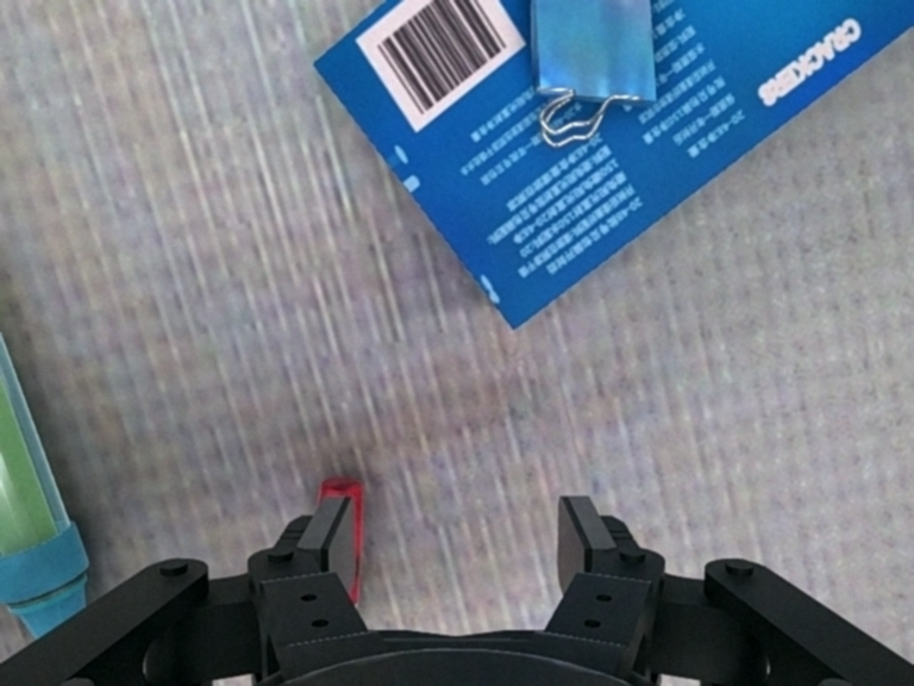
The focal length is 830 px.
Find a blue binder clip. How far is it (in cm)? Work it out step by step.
Location: (617, 64)
Endpoints: (532, 74), (654, 70)
Apparent size = √((654 − 532)² + (74 − 70)²) = 122 px
True size ≈ 3.3 cm
Depth = focal length × true size ÷ apparent size = 830 × 3.3 ÷ 122 = 22.5 cm
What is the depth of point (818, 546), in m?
0.315
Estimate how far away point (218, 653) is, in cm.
14.8
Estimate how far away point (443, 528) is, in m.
0.314
